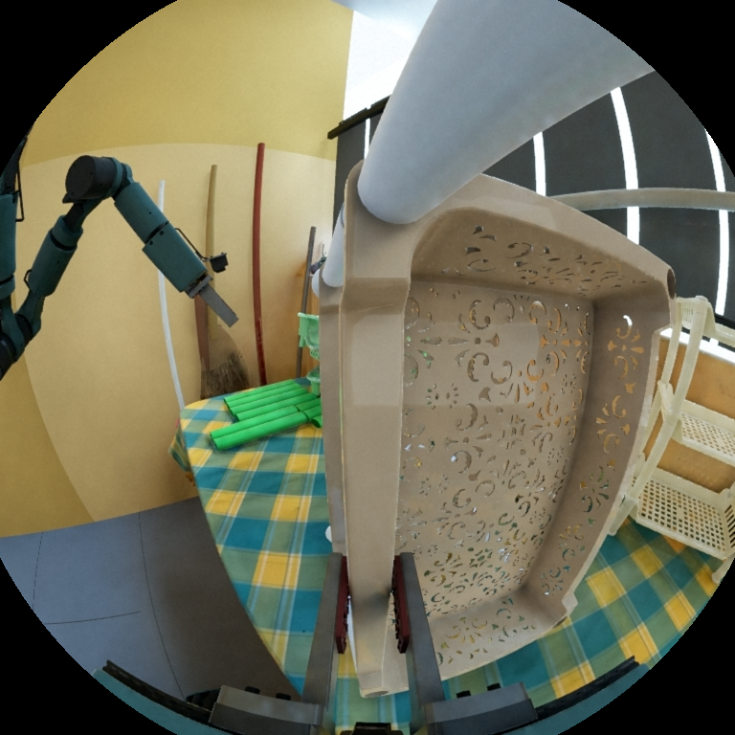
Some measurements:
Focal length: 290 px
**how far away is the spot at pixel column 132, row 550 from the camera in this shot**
about 677 millimeters

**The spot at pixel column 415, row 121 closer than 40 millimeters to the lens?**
yes

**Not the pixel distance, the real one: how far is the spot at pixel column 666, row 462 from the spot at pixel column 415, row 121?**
about 611 millimeters

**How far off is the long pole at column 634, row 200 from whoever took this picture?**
about 267 millimeters

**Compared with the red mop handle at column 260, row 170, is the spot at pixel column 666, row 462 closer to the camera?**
yes

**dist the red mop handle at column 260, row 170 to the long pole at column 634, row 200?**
about 1119 millimeters

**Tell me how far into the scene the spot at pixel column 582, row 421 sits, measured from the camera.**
about 140 millimeters

